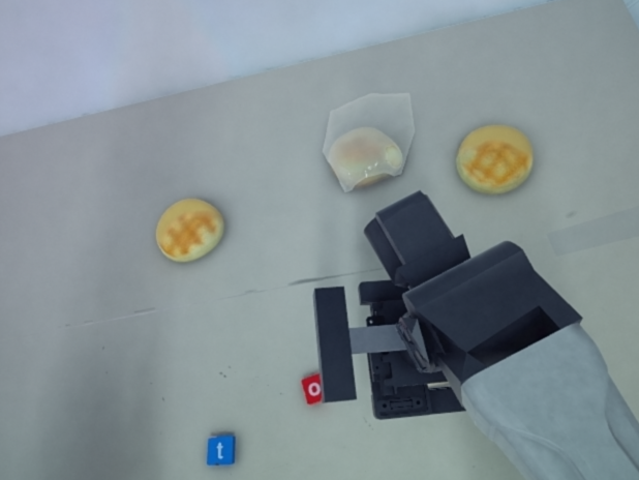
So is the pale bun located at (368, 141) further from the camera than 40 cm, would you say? Yep.
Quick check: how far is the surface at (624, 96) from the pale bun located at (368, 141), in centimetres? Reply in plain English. approx 35.4 cm
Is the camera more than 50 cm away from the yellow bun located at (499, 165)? Yep.
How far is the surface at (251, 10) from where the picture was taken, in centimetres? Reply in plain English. Roughly 70.3 cm.
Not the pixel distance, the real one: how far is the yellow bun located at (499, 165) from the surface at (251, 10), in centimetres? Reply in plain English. Close to 42.9 cm.
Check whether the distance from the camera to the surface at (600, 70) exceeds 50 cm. Yep.
